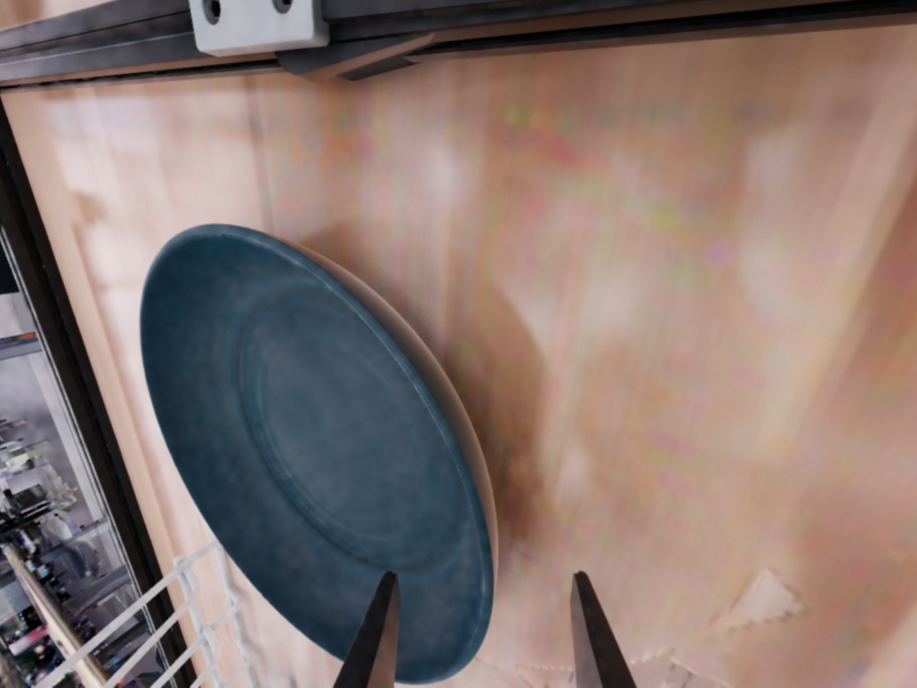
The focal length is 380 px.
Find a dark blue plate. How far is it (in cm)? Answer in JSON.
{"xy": [249, 414], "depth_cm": 20.3}
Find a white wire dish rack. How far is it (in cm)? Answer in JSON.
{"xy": [181, 571], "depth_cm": 25.3}
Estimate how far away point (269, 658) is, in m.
0.323
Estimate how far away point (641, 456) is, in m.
0.109
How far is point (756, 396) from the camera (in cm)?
9.1
